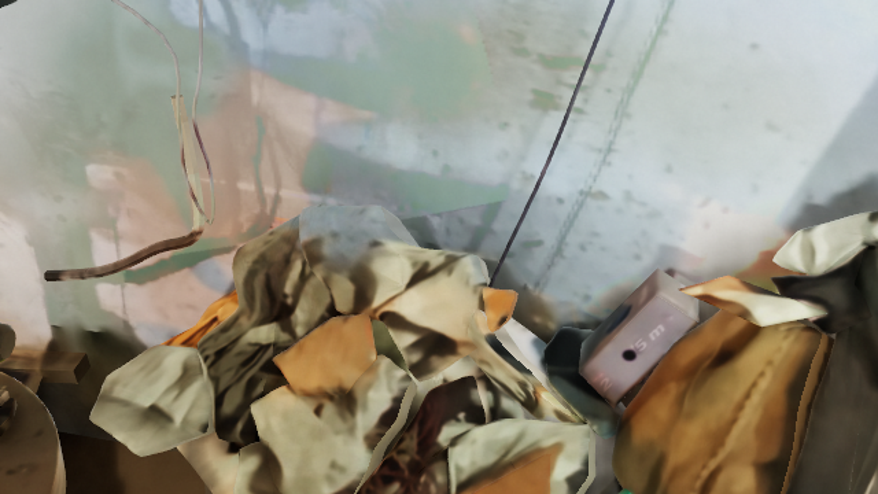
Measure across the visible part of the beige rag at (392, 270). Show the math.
Physical size ≈ 25.3 cm
Edges: (320, 207), (467, 335)
Apparent size = √((467 − 320)² + (335 − 207)²) = 195 px
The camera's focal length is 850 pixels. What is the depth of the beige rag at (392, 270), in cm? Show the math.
Distance from the camera = focal length × physical size ÷ apparent size = 850 × 25.3 ÷ 195 = 110.3 cm
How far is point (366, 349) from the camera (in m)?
1.062
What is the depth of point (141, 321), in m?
1.436
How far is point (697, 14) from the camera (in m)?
1.066
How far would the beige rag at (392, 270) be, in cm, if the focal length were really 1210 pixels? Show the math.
Distance from the camera = focal length × physical size ÷ apparent size = 1210 × 25.3 ÷ 195 = 157.0 cm
